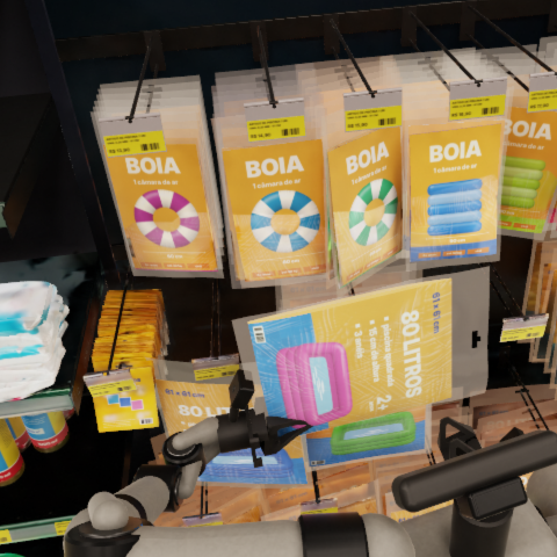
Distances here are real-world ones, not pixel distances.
distance from the spot at (445, 521) to the spot at (413, 482) = 15.8 cm
camera-to-spot at (290, 397) distance = 102.8 cm
depth of the spot at (117, 190) = 116.4 cm
the spot at (471, 156) → the spot at (431, 496) length = 59.5 cm
Euclidean distance the spot at (290, 397) to the spot at (20, 134) = 63.7 cm
the spot at (20, 134) z distance from camera = 120.9 cm
the spot at (413, 482) camera depth = 67.6 cm
the spot at (431, 496)/the spot at (471, 156) closer to camera = The spot at (431, 496)
